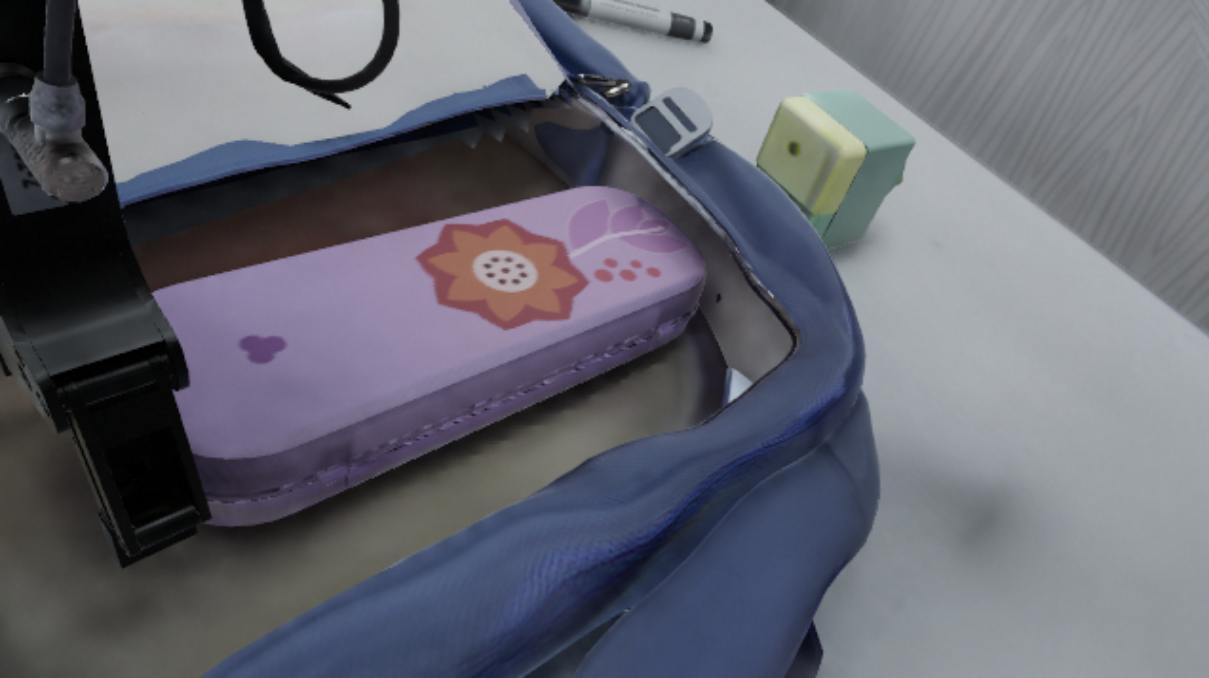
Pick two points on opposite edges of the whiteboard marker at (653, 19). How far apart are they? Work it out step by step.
Physical size ≈ 9.7 cm
Opposite edges: (591, 5), (712, 33)
Size in the image = sqrt((712 - 591)^2 + (33 - 5)^2) = 124 px
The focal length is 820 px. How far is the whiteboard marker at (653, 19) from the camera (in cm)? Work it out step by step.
Depth = focal length * physical size / size in the image = 820 * 9.7 / 124 = 64.1 cm
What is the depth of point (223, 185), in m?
0.305
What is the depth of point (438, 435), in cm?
27.7
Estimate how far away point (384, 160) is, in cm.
33.1
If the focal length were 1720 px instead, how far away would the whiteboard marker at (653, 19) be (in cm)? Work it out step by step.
Depth = focal length * physical size / size in the image = 1720 * 9.7 / 124 = 134.5 cm
